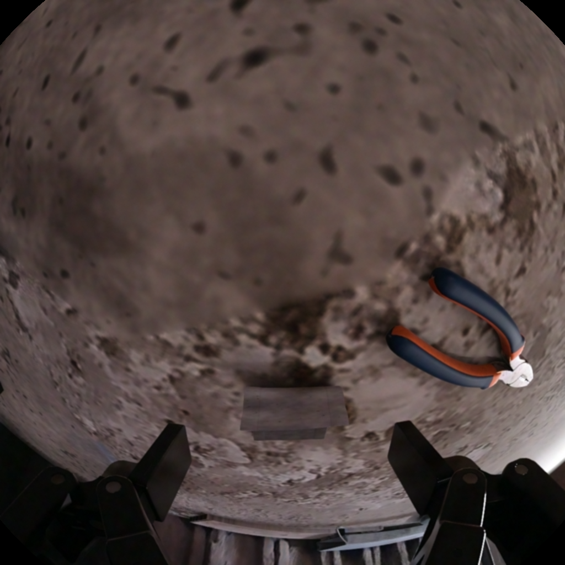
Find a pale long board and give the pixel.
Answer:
(252, 529)

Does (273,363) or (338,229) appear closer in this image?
(338,229)

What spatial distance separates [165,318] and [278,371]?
0.228 ft

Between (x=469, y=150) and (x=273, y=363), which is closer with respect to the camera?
(x=469, y=150)

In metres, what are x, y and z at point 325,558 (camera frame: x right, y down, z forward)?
(0.103, 0.659, 0.340)

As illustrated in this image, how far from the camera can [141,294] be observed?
12.0cm

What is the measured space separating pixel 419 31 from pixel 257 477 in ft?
1.18

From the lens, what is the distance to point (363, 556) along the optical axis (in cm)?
35.9

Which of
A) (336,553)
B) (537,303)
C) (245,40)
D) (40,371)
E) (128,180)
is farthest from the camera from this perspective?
(336,553)

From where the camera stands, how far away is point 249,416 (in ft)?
0.39

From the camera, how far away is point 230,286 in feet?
0.39

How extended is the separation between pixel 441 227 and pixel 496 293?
6.7 cm

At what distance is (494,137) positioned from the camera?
83mm

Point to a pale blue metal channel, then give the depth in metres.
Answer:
(332, 544), 0.371 metres

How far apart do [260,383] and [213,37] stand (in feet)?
0.60

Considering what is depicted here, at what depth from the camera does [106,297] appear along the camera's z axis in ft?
0.40

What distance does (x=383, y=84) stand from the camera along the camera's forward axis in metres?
0.08

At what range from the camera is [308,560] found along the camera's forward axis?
1.085ft

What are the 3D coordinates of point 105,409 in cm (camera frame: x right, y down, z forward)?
(-15.8, 11.3, 16.8)
